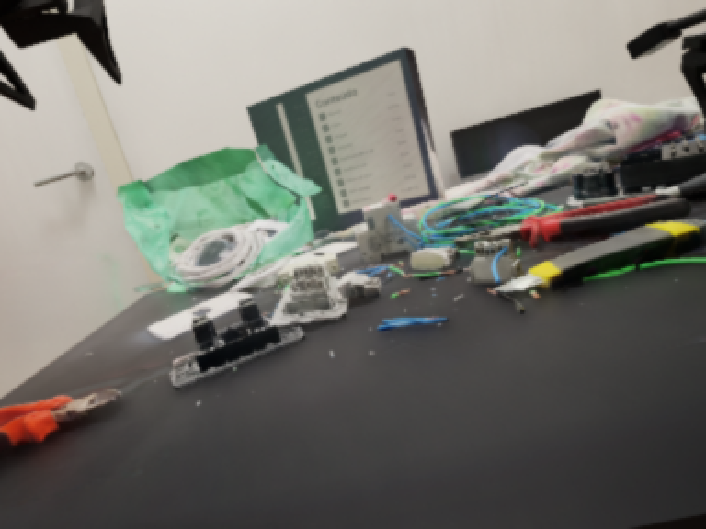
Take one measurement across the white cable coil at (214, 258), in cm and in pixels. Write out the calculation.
Real span ≈ 14.6 cm
Edge pixels: (182, 277), (262, 231)
Span in pixels = √((262 - 182)² + (277 - 231)²) = 92 px
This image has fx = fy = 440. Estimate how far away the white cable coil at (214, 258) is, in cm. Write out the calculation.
Depth = focal length × real span / span in pixels = 440 × 14.6 / 92 = 69.8 cm
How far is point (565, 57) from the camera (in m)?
1.05
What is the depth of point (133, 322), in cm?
60.3
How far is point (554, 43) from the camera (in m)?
1.05
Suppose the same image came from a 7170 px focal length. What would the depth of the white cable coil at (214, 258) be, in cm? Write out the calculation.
Depth = focal length × real span / span in pixels = 7170 × 14.6 / 92 = 1137.8 cm
